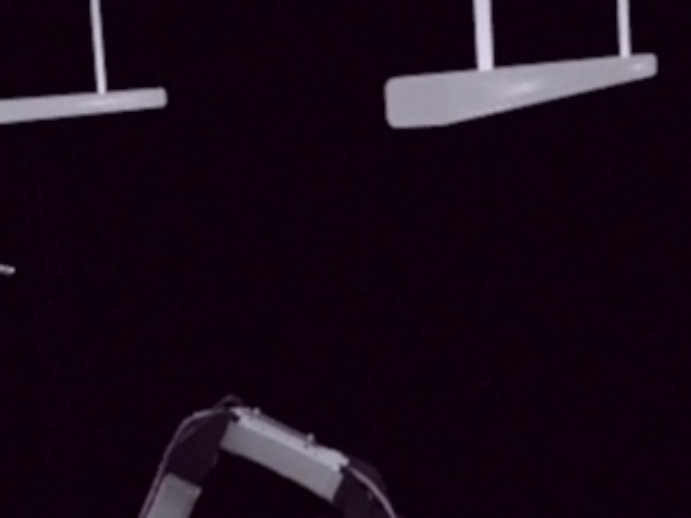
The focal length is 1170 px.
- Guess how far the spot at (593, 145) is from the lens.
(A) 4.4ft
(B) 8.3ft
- B
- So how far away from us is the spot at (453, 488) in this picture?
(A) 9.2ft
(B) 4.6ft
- A
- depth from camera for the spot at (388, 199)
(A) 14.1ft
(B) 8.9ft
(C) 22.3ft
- B
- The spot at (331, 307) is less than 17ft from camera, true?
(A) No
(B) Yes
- B
